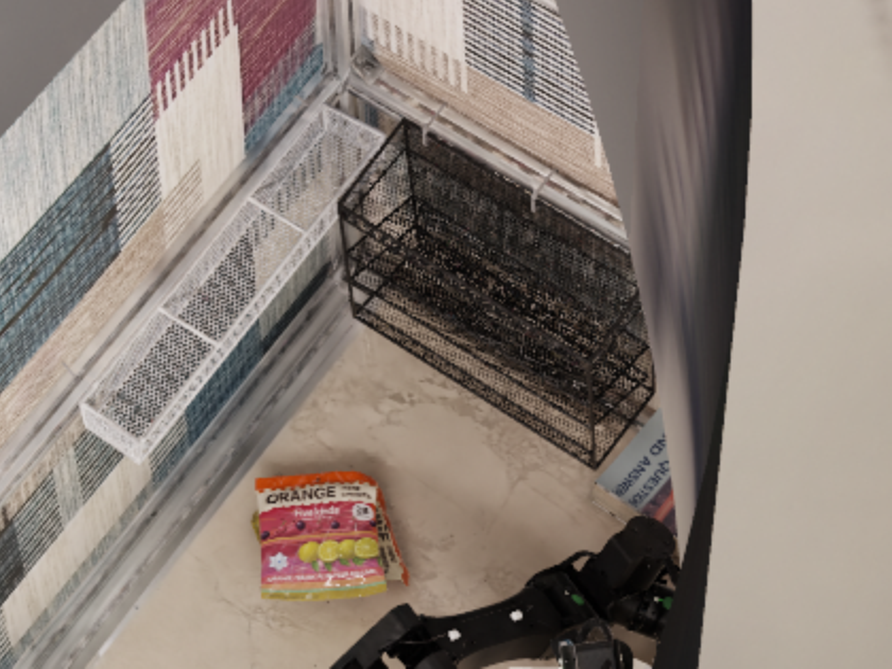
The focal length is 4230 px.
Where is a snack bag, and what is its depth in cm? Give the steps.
Pixel: (330, 534)
Opposite edges: (261, 541), (377, 531)
Apparent span = √((377 - 261)² + (541 - 531)²) = 116 px
Actual span ≈ 12.6 cm
Depth = focal length · actual span / apparent span = 4230 · 12.6 / 116 = 459.5 cm
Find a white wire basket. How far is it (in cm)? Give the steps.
Pixel: (98, 417)
Opposite edges: (199, 252), (267, 305)
Apparent span = √((267 - 199)² + (305 - 252)²) = 86 px
Actual span ≈ 9.5 cm
Depth = focal length · actual span / apparent span = 4230 · 9.5 / 86 = 467.3 cm
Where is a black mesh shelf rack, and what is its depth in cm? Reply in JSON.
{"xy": [570, 353], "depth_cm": 434.1}
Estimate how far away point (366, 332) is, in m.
4.766
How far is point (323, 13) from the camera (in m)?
4.391
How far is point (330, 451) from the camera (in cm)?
469.7
